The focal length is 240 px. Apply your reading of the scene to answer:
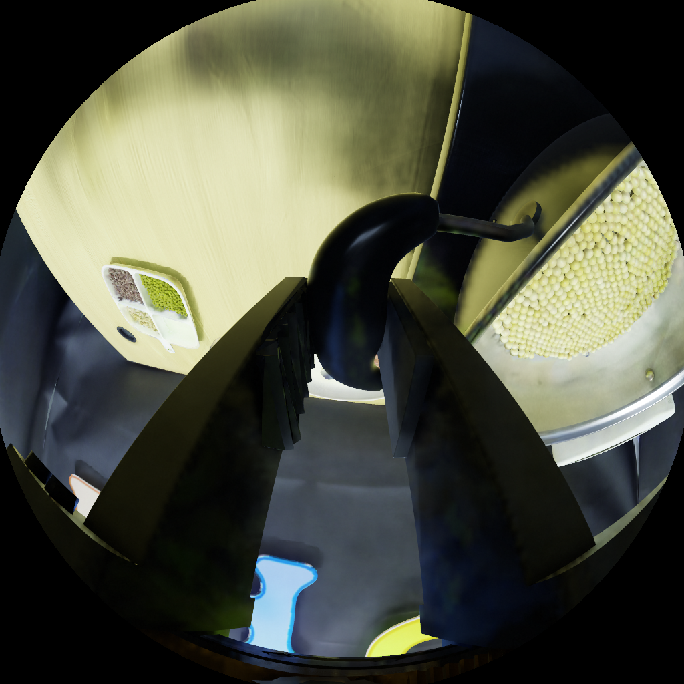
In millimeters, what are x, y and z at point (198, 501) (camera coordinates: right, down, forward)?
(-15, 16, 18)

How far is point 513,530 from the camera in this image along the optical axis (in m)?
0.01

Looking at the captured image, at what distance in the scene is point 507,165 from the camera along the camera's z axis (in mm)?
82

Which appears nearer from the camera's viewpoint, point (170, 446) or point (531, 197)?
point (170, 446)

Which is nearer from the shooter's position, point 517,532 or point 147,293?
point 517,532

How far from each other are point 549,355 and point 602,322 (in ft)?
0.20

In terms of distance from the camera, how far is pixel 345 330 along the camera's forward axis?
2.46 inches

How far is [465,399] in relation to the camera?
26mm

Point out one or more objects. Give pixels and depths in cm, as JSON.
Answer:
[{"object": "white divided dish", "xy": [180, 325], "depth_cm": 32.9}]

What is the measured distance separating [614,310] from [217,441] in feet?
0.84

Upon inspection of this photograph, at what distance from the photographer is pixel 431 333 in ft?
0.13

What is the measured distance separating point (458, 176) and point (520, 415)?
126mm

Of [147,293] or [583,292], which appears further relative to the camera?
[147,293]

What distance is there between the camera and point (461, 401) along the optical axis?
0.084 ft

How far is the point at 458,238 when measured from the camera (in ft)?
0.41

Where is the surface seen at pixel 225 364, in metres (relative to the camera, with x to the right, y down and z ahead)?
(-0.017, 0.003, 0.032)

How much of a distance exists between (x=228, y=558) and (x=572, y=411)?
0.28 meters

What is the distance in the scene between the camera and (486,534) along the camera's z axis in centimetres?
1.5
